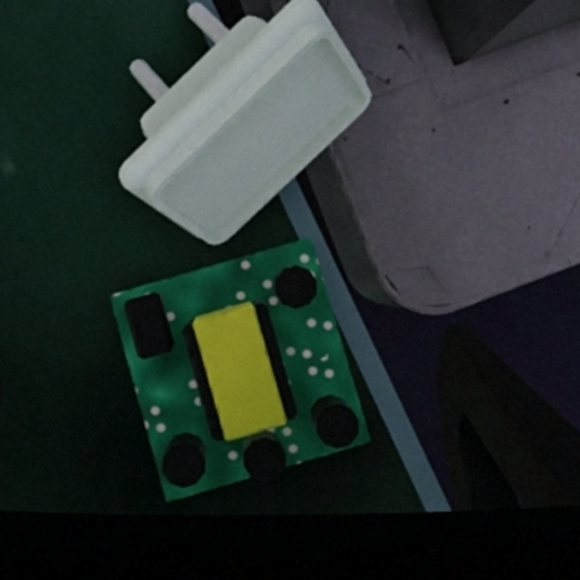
Determine whether the spot at pixel (366, 29) or the green circuit board located at (274, 403) is closer to the camera.
a: the green circuit board located at (274, 403)
b: the spot at pixel (366, 29)
Answer: a
Give me the range from the camera to the spot at pixel (527, 545).
a: 1 cm
b: 2 cm
Answer: b
Estimate the camera's range to the spot at pixel (556, 0).
a: 10 cm
b: 32 cm
c: 18 cm
d: 56 cm
Answer: d
Can you tell me whether the spot at pixel (528, 158) or the spot at pixel (235, 179) is closer to the camera?
a: the spot at pixel (235, 179)
b: the spot at pixel (528, 158)
Answer: a
Determine whether the spot at pixel (405, 145) is located at a distance greater than 110 cm from the camera.
a: Yes
b: No
Answer: b
Determine whether the spot at pixel (321, 0) is located at a distance greater than 130 cm from the camera.
a: No
b: Yes
Answer: a
How far is the green circuit board located at (274, 403) from the spot at pixel (366, 29)?
a: 57 cm
b: 13 cm
c: 6 cm
d: 27 cm
Answer: a
